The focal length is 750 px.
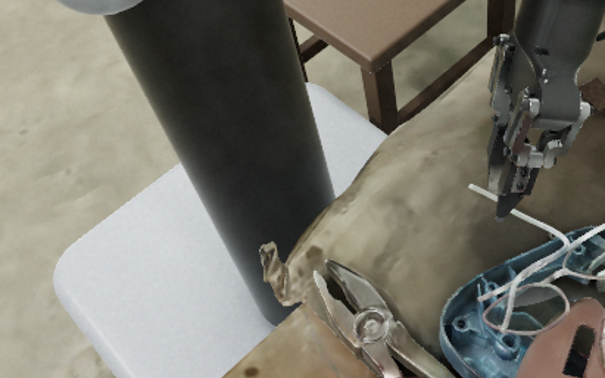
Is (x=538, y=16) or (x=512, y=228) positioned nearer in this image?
(x=538, y=16)

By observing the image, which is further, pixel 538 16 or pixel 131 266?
pixel 131 266

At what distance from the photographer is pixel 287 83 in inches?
23.25

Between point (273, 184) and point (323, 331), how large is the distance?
0.14 metres

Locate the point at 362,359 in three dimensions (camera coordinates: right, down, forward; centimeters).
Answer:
(4.5, 12.7, 56.0)

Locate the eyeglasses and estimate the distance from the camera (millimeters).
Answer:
(540, 314), 518 millimeters

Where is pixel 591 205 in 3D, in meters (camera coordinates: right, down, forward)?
(0.235, 0.013, 0.596)

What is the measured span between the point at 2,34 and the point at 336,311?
1451 millimetres

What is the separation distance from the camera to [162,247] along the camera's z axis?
1.01m

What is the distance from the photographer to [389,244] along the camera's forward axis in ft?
2.00

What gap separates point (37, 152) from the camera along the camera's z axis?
59.58 inches

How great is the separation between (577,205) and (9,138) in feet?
4.13

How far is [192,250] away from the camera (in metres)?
0.99

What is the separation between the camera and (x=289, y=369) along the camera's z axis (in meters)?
0.57

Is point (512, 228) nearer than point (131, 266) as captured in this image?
Yes

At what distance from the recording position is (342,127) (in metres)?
1.07

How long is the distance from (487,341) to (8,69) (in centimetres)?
142.1

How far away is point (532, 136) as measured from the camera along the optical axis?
64.4cm

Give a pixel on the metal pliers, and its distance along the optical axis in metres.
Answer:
(389, 336), 0.548 metres
